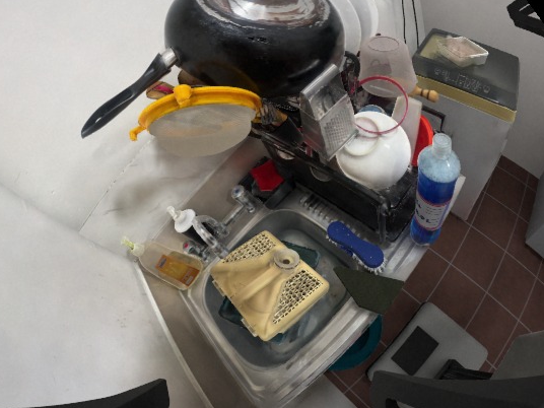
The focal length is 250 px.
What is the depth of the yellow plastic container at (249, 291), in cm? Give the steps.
Real size ≈ 19.0 cm
Edge pixels: (236, 309), (299, 258)
Size in the image = √((299 − 236)² + (309 − 258)²) = 81 px
Distance from the camera = focal length × real size / size in the image = 250 × 19.0 / 81 = 58.6 cm
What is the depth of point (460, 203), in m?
1.03
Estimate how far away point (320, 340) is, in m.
0.49
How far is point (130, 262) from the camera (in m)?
0.64
